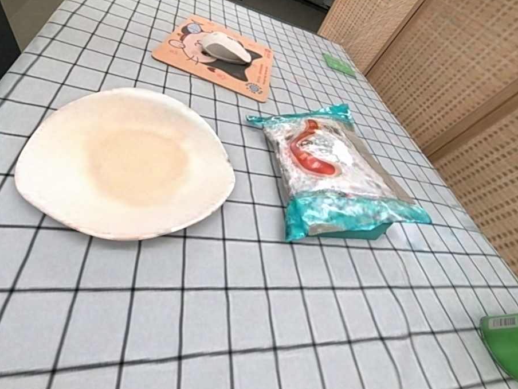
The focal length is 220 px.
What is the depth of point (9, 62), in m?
0.411
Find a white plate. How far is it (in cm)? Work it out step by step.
Pixel: (71, 174)
Edge pixels: (25, 198), (216, 134)
Span in pixels = sqrt((216 - 25)^2 + (198 - 134)^2) = 201 px
Physical span ≈ 19.6 cm
Distance from the camera = focal length * physical span / span in pixels = 220 * 19.6 / 201 = 21.5 cm
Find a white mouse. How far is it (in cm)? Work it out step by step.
Pixel: (232, 52)
Edge pixels: (203, 37), (250, 61)
Span in pixels = sqrt((250 - 203)^2 + (61 - 37)^2) = 53 px
Physical span ≈ 9.7 cm
Distance from the camera = focal length * physical span / span in pixels = 220 * 9.7 / 53 = 40.3 cm
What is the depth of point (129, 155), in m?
0.238
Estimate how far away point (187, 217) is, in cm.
19.5
